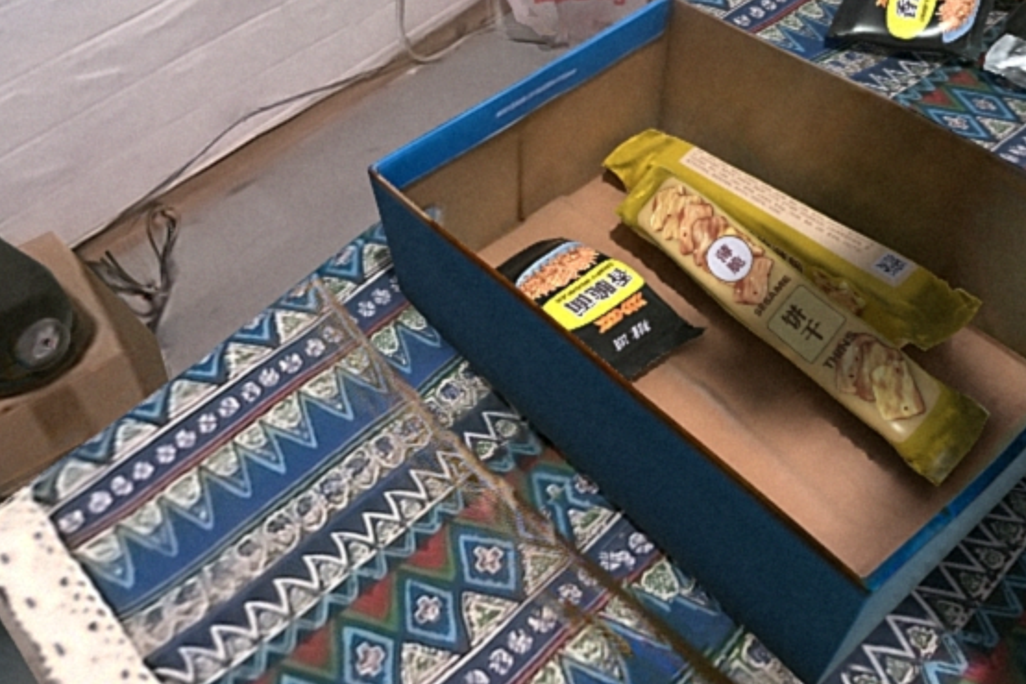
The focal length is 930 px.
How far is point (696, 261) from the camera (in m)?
0.54
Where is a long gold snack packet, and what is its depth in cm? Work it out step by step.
Position in the image: (877, 372)
Opposite edges: (634, 186), (966, 452)
Size in pixels = sqrt((966 - 634)^2 + (452 - 186)^2) = 425 px
True size ≈ 23.0 cm
Distance from the camera = focal length * true size / size in pixels = 930 * 23.0 / 425 = 50.3 cm
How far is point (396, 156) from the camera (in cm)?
51.9
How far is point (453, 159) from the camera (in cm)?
54.8
